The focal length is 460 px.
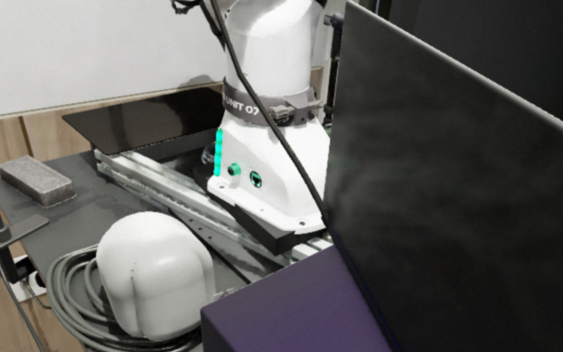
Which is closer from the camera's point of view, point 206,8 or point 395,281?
point 395,281

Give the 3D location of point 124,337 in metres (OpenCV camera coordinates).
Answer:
(-0.165, 0.172, 0.486)

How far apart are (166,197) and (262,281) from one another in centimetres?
32.8

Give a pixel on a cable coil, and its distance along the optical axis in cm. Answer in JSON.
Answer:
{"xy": [69, 311], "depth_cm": 51.4}

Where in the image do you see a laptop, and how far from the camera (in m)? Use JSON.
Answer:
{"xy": [505, 303], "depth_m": 0.219}

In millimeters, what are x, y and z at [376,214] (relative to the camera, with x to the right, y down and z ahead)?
(77, 31, 361)

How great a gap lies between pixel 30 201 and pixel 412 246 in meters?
0.622

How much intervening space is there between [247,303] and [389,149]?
0.585 feet

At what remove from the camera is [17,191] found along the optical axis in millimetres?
743

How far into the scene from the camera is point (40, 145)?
1.171 meters

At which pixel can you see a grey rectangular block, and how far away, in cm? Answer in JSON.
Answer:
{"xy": [55, 190], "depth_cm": 70.6}

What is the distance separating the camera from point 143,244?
18.33 inches

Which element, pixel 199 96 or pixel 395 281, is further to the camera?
pixel 199 96

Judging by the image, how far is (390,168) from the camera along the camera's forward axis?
0.334 meters

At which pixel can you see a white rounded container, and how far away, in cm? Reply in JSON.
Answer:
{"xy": [174, 273], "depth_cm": 43.6}

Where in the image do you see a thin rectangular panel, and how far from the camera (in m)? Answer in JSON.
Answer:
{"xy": [143, 119], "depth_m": 0.859}

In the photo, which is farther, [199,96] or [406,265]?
[199,96]

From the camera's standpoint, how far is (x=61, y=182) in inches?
28.42

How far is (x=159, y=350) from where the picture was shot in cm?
48.2

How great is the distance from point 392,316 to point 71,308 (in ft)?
1.226

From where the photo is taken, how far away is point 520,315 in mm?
209

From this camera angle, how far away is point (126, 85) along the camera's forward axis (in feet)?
4.040
